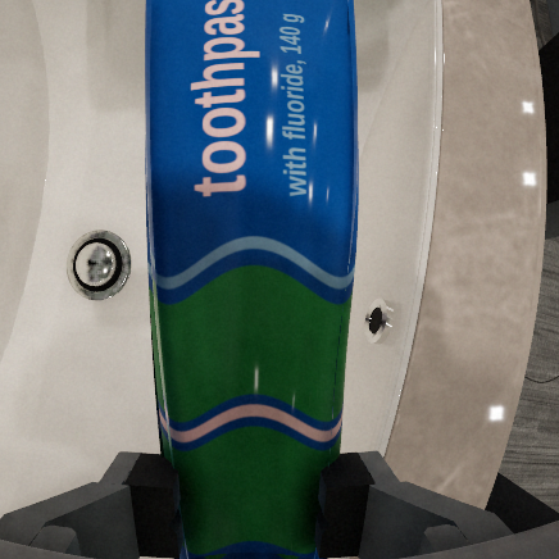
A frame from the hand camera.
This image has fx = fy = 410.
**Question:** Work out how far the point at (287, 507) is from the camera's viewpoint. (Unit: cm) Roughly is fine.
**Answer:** It's about 7 centimetres away.

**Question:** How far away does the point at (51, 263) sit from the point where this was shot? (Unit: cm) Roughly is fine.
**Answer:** About 33 centimetres.

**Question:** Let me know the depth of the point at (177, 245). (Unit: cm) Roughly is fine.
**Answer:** 7 centimetres from the camera.

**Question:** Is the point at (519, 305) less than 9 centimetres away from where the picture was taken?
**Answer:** no

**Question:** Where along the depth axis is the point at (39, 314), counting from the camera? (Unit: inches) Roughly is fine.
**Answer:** I'd estimate 13 inches.

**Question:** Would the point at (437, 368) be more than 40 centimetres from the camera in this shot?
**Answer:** no

